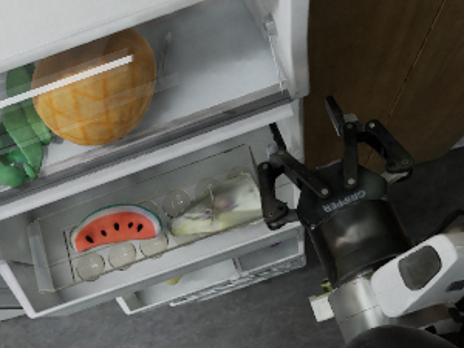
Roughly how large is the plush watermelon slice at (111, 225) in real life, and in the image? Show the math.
Actual size ≈ 12.7 cm
Edges: (72, 233), (158, 216)
Size in the image = √((158 - 72)² + (233 - 216)²) = 88 px
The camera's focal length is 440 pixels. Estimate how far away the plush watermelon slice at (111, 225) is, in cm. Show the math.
Depth = focal length · actual size / size in the image = 440 · 12.7 / 88 = 63.5 cm
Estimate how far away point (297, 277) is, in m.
1.822
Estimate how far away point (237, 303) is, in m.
1.825
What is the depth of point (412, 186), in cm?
185.5
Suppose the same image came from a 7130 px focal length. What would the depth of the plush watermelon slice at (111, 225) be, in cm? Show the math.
Depth = focal length · actual size / size in the image = 7130 · 12.7 / 88 = 1029.0 cm
